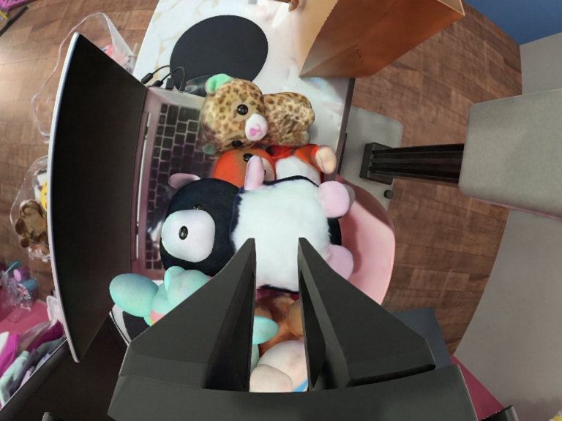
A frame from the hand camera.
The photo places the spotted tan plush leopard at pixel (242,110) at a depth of 34.2 centimetres.
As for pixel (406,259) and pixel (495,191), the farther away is pixel (406,259).
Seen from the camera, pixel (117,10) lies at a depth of 98.1 centimetres.
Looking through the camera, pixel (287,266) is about 27.8 centimetres away.
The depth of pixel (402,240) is 139.2 centimetres.
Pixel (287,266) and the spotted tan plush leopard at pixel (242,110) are 21.8 centimetres apart.
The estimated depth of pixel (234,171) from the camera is 37.2 centimetres.
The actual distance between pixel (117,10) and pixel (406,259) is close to 228.7 centimetres.
